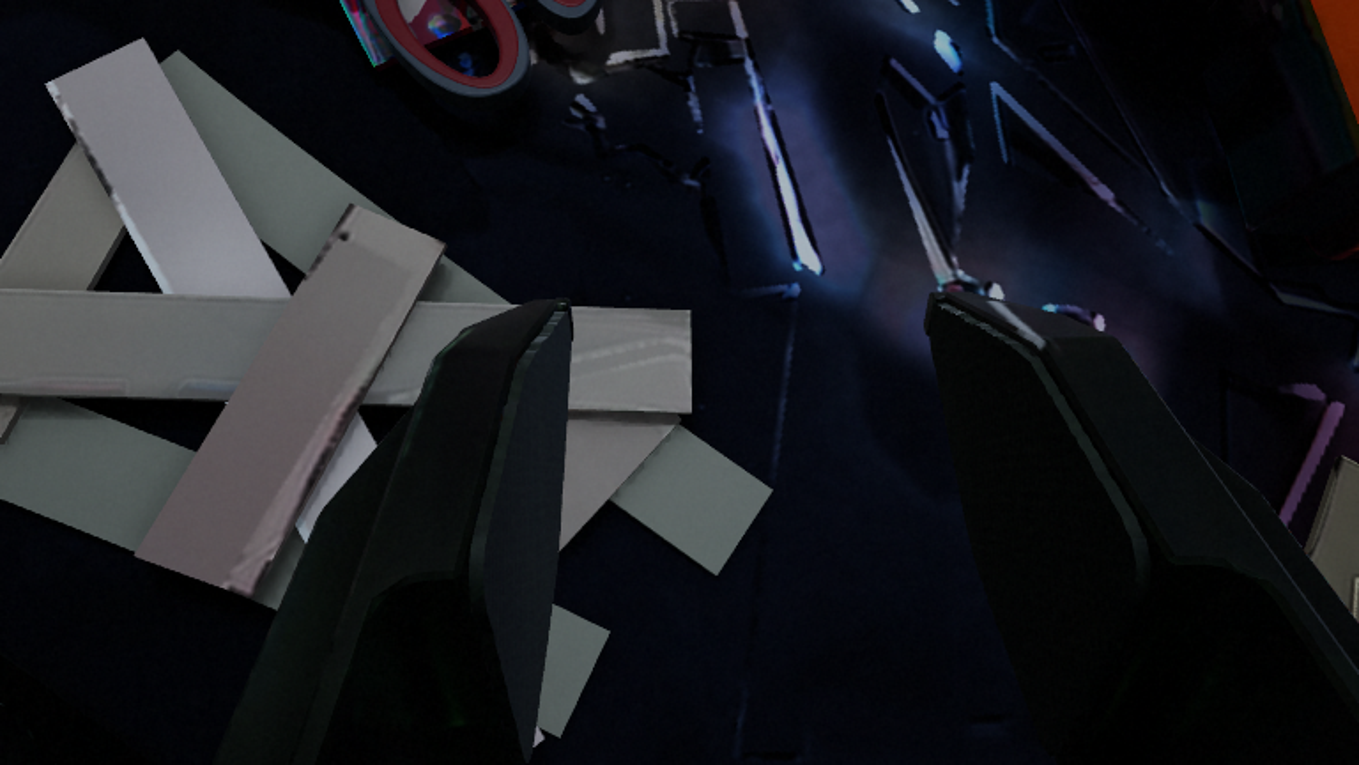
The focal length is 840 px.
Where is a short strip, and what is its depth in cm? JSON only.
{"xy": [230, 544], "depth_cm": 22.9}
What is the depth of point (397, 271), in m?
0.253
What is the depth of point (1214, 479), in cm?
6.0
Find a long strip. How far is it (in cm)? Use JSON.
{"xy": [161, 347], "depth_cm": 24.4}
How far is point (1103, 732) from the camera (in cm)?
6.7
